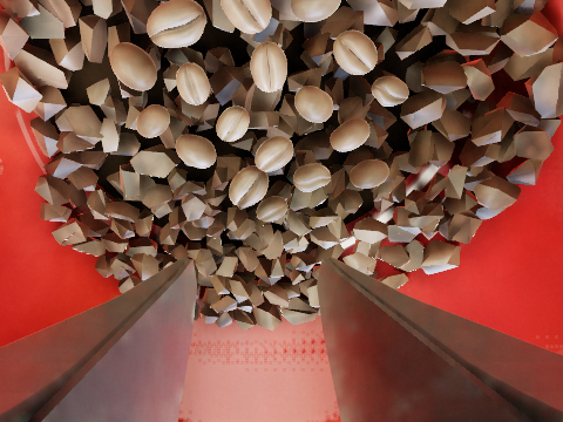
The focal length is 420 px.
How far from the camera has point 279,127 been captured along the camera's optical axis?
0.10m

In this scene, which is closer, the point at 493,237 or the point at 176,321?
the point at 176,321

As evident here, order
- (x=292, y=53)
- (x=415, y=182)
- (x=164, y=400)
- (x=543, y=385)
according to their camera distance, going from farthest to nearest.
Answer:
(x=415, y=182)
(x=292, y=53)
(x=164, y=400)
(x=543, y=385)

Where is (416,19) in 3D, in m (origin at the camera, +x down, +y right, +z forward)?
(-0.040, 0.028, 0.089)

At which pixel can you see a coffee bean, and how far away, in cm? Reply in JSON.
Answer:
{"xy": [270, 149], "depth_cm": 9.4}

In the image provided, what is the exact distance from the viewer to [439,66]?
0.304 feet

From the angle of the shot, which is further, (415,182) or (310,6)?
(415,182)

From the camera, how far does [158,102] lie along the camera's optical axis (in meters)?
0.10

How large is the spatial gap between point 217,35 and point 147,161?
35 mm

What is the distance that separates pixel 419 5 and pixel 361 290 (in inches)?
2.15

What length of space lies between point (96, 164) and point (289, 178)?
5.0 centimetres

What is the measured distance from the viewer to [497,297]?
11.0 centimetres

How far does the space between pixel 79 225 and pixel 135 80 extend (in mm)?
49

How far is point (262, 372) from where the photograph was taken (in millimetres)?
130

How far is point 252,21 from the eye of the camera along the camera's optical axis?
7.4 cm

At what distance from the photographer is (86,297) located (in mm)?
116

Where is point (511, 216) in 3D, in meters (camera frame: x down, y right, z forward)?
(0.001, 0.056, 0.107)

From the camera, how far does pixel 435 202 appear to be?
0.12m
